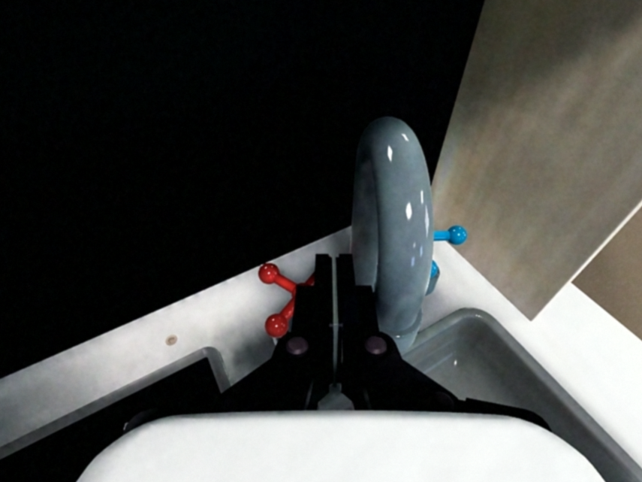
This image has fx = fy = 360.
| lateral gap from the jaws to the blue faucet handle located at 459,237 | Right: 81 millimetres. |
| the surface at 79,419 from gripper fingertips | 187 millimetres. |
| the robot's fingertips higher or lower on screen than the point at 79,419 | Higher. |
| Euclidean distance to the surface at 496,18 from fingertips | 169 millimetres. |
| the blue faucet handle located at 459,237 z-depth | 226 millimetres. |
